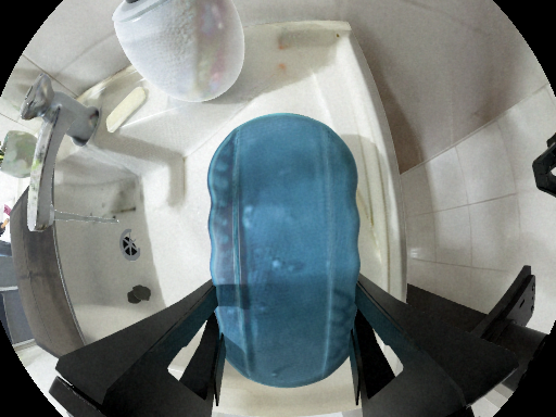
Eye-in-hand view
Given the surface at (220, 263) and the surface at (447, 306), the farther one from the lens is the surface at (447, 306).
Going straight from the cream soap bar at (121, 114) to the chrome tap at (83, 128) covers 6.0 cm.
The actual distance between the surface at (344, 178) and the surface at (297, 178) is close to 1.9 cm.
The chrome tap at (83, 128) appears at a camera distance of 13.6 cm.
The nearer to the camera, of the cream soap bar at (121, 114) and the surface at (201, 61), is the surface at (201, 61).
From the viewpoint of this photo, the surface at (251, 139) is 7.8 cm away.
